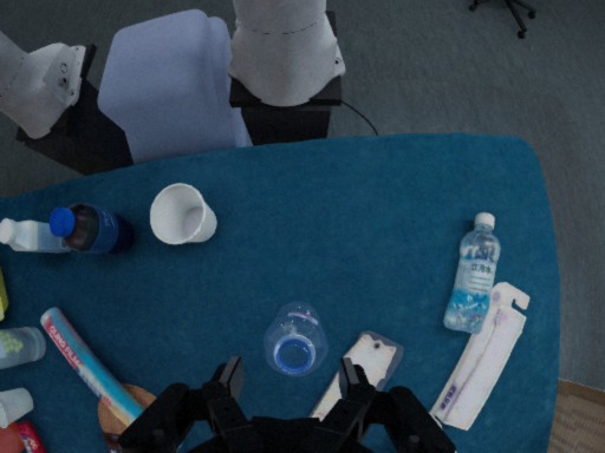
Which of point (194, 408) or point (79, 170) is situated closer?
point (194, 408)

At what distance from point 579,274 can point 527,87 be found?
1073mm

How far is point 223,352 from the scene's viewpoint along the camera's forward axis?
1.289 feet

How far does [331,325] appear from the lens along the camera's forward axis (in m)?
0.399

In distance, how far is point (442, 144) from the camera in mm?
437

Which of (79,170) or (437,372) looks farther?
(79,170)

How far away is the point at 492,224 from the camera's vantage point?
37.6 cm

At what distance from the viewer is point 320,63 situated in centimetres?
37.9

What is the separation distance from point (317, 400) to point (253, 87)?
46.0cm

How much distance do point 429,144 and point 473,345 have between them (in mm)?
314

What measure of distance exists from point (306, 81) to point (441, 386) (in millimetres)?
485

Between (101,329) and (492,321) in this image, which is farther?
(101,329)

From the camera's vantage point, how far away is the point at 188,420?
133 mm

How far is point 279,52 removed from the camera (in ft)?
1.077

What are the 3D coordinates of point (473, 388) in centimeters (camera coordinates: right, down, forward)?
(24.4, 23.2, 34.8)

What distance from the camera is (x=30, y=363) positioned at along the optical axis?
381mm

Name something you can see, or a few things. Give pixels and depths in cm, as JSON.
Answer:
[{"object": "dark bottle", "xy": [98, 224], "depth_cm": 32.0}, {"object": "white cup", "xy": [168, 215], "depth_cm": 37.4}, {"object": "plastic food wrap roll", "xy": [104, 385], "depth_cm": 34.5}, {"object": "long white box", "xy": [485, 348], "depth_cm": 35.8}]

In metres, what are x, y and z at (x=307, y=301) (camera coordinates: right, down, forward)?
(0.007, 0.101, 0.404)
